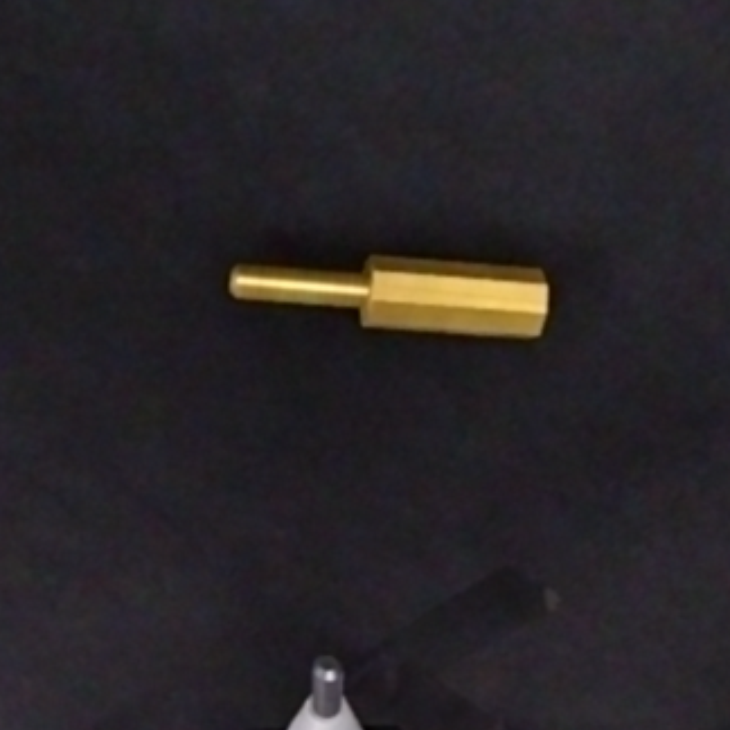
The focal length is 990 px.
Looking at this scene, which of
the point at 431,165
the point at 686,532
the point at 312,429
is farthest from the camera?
the point at 686,532

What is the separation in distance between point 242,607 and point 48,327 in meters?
0.08

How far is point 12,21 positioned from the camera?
0.12 meters

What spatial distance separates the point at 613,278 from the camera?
15.5 cm

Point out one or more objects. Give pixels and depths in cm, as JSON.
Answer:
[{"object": "peg", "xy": [476, 289], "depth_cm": 14.4}]

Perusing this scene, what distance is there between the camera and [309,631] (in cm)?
20.8

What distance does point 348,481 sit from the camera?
0.591 feet

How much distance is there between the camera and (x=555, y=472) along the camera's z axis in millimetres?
182

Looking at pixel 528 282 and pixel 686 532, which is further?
pixel 686 532

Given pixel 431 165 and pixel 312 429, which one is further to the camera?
pixel 312 429

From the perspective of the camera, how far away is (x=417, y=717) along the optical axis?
0.23 meters

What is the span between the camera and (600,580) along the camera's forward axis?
204mm

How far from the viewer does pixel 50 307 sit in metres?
0.15

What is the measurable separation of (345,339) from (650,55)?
0.06 metres

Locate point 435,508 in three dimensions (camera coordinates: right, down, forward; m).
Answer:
(0.013, 0.026, 0.186)

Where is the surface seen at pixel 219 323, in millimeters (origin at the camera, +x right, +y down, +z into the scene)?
(-23, -7, 155)

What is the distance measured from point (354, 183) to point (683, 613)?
0.410ft

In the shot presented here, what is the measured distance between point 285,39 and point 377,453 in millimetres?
78
